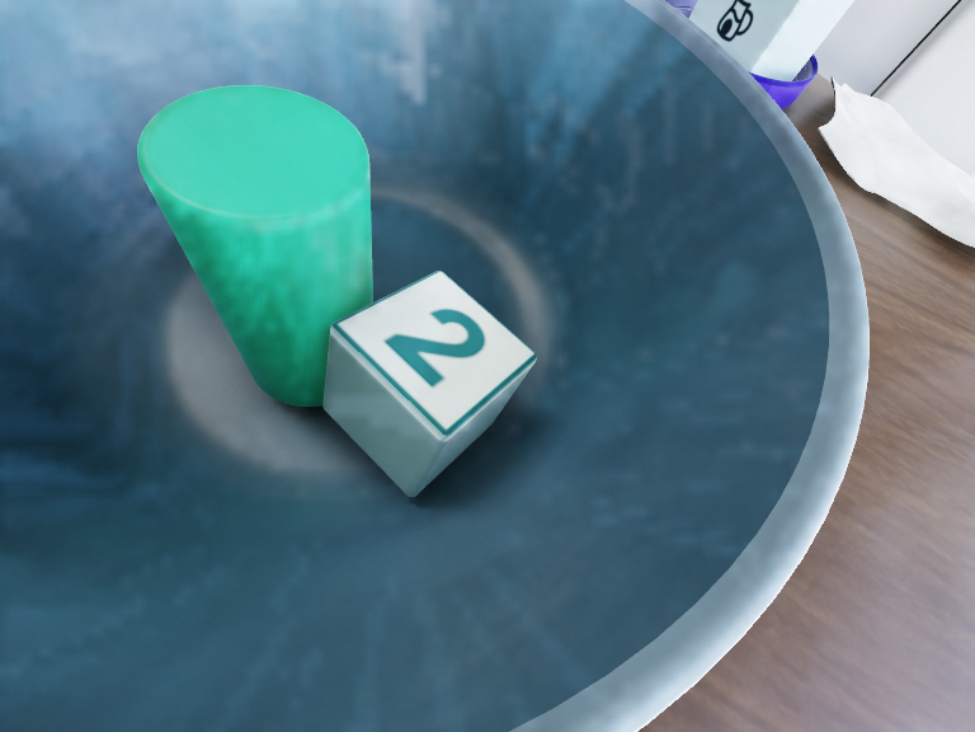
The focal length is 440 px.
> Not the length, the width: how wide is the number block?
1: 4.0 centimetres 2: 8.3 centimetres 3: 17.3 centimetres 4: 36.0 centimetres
1
